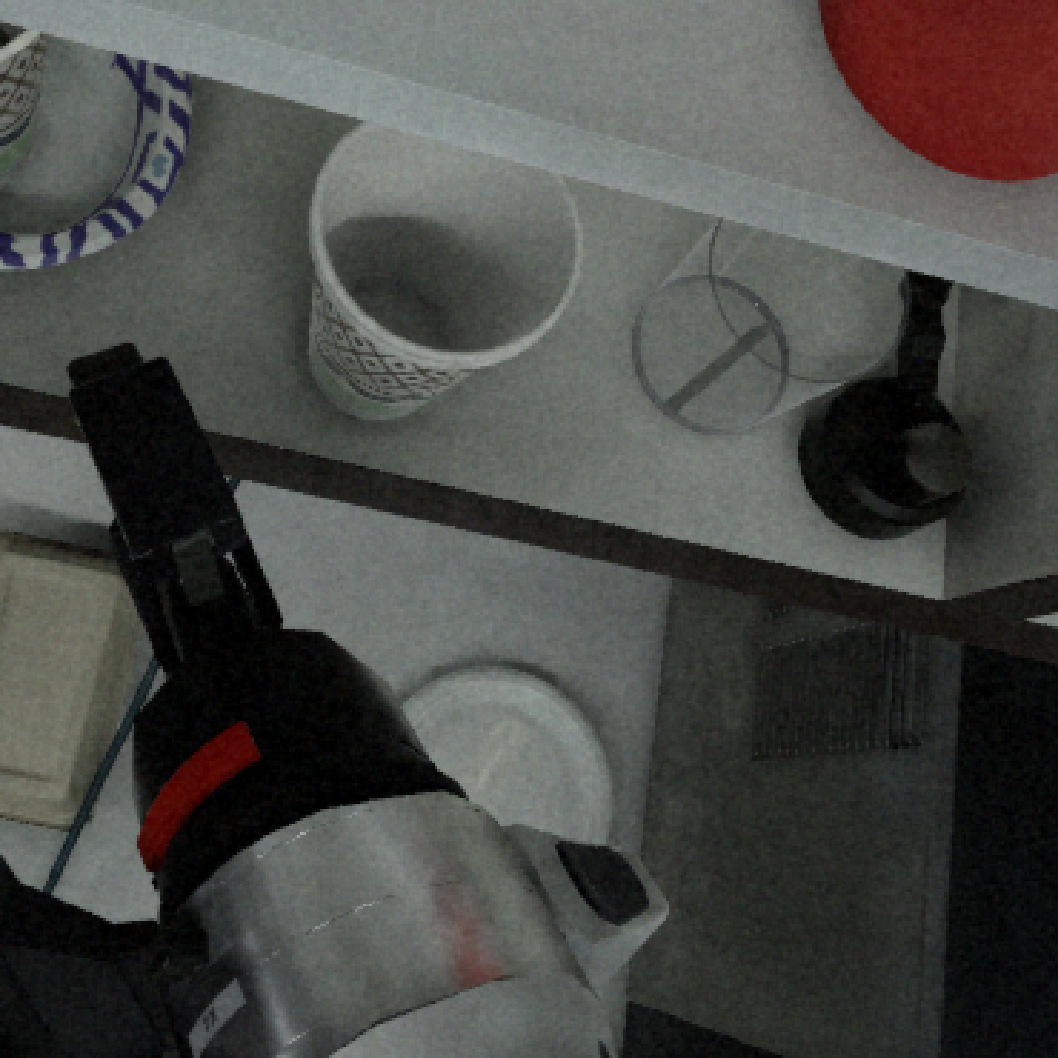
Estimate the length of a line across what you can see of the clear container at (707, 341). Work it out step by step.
Actual size ≈ 9.9 cm
Opposite edges: (641, 306), (874, 369)
Size in pixels = √((874 − 641)² + (369 − 306)²) = 241 px
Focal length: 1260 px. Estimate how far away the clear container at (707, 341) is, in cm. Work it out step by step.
Distance = focal length × actual size / size in pixels = 1260 × 9.9 / 241 = 51.8 cm
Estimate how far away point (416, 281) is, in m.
0.505
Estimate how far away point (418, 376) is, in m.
0.426
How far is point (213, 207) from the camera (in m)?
0.518
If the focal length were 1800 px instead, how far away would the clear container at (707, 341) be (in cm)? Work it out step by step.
Distance = focal length × actual size / size in pixels = 1800 × 9.9 / 241 = 73.9 cm
